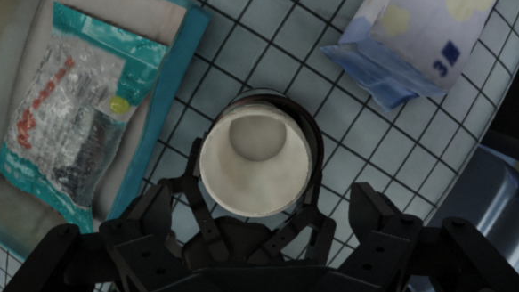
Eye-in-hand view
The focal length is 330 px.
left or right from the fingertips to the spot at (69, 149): left
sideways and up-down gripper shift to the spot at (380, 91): 12.0 centimetres to the right, 3.6 centimetres up
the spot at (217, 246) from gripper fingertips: 9.4 centimetres
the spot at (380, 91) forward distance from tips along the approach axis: 16.0 centimetres
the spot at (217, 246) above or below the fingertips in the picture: below
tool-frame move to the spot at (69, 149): 18.2 centimetres to the left, 1.0 centimetres down, 13.2 centimetres forward
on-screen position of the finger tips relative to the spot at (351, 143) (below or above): below
